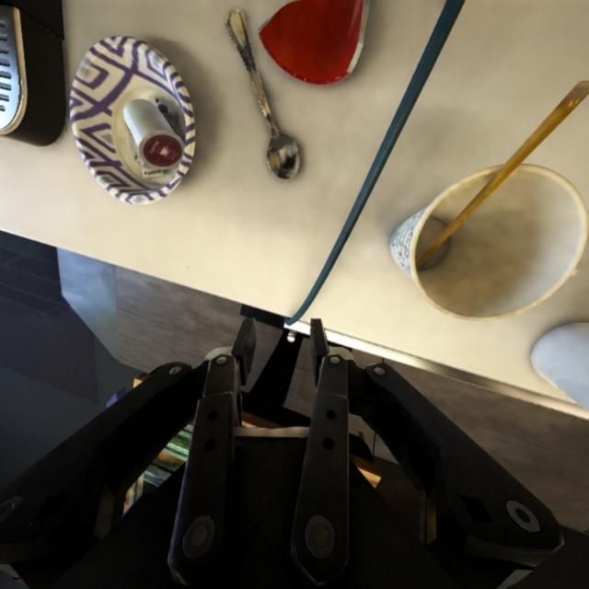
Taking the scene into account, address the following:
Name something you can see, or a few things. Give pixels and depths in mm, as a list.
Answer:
- large red mug shard [312,51]: 199 mm
- coffee pod [150,135]: 207 mm
- metal spoon [282,161]: 232 mm
- light brown stick [534,139]: 92 mm
- patterned paper bowl [108,64]: 214 mm

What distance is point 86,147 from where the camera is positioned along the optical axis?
237 mm

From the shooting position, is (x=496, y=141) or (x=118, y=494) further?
(x=496, y=141)

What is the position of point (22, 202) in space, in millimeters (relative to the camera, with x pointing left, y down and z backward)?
(416, -140, -318)

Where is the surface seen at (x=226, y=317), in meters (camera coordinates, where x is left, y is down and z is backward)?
(0.427, 0.148, -1.315)

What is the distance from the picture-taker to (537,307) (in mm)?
226

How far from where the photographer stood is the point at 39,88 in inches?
9.31

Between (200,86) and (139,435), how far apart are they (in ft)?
1.07

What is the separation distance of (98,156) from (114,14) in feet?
0.49

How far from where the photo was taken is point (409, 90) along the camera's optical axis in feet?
0.40

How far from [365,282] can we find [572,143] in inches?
8.42

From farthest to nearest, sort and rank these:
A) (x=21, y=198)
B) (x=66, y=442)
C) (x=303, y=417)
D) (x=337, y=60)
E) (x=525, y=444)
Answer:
(x=525, y=444)
(x=303, y=417)
(x=21, y=198)
(x=337, y=60)
(x=66, y=442)

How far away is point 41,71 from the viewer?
235mm

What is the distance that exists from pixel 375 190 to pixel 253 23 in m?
0.20

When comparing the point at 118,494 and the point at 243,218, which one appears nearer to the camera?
the point at 118,494

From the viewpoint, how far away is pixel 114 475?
0.07 m

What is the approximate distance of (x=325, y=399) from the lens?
7.2 cm

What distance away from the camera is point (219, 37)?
215 millimetres
